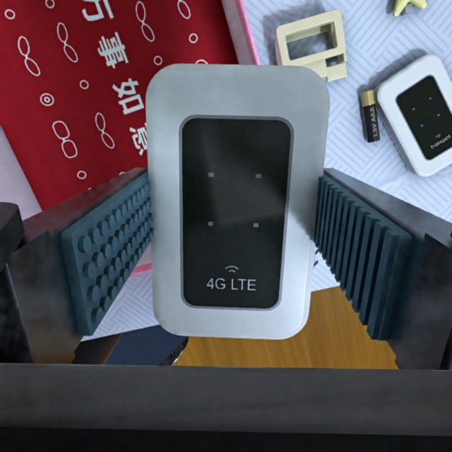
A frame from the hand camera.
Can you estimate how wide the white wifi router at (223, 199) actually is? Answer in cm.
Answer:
5.3 centimeters
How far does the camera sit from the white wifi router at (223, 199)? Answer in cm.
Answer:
10.1 centimeters
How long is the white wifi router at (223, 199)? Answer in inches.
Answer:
3.6 inches
